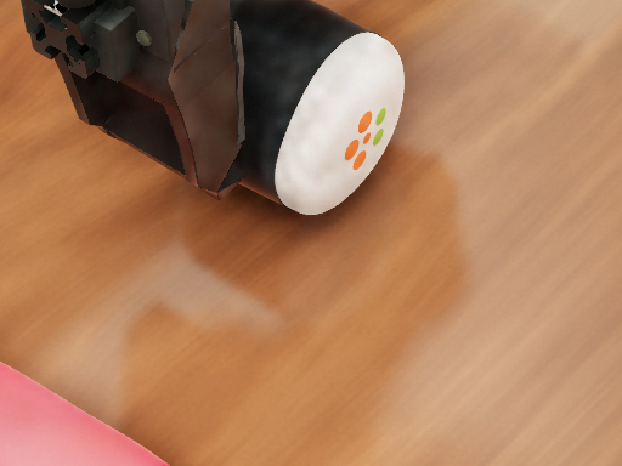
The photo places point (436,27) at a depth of 34.2 cm.
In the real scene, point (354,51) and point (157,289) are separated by 5.3 cm, point to point.
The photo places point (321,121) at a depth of 28.9 cm.
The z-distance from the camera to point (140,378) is 28.9 cm.
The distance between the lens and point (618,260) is 30.3 cm.
